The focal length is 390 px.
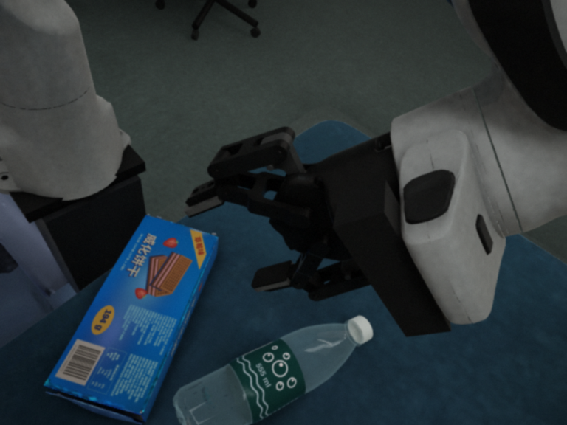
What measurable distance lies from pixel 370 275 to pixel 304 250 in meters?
0.100

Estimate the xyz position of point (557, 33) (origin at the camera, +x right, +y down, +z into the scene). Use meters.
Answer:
(0.095, -0.062, 0.134)

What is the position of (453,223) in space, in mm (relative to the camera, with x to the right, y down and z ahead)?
(71, 4, 162)

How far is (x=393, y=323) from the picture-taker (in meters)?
0.517

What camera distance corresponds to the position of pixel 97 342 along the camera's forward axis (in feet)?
1.272

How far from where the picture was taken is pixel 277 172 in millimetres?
644

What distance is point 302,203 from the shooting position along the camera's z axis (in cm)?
26.1

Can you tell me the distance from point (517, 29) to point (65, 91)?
1.434 feet

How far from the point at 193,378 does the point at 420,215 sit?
1.167ft

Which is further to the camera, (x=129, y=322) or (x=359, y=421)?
(x=359, y=421)

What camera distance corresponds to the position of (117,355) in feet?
1.260

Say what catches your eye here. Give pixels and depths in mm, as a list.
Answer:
- blue cookie box (152, 327): 407 mm
- clear water bottle (207, 396): 365 mm

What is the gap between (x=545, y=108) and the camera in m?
0.159

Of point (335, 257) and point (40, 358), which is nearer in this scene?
point (335, 257)

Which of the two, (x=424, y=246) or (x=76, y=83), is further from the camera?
(x=76, y=83)

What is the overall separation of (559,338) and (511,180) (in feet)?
1.663

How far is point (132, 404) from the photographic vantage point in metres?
0.362

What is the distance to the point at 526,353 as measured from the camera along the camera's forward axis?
0.528 metres
